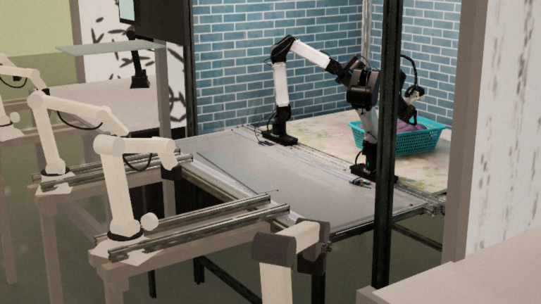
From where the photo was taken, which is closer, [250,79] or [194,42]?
[194,42]

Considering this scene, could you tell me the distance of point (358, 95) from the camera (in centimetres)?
215.1

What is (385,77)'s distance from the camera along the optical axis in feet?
6.107

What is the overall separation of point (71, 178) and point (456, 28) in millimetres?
1795

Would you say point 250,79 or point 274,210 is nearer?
point 274,210

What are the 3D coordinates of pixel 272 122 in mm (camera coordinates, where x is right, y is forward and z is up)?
(11, 2846, 129)

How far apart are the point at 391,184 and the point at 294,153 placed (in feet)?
2.612

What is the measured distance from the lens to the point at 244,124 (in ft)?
10.251

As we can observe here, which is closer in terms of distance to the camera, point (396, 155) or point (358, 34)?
point (396, 155)

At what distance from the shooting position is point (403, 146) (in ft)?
8.618

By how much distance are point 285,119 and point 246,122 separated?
37.1cm

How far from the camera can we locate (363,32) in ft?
11.188

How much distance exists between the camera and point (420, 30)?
3.111 metres

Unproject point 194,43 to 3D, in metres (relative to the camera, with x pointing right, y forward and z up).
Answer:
(-0.337, 2.851, 0.480)

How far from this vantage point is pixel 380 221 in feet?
6.477

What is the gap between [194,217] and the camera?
201.0 centimetres

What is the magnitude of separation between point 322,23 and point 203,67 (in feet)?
2.282
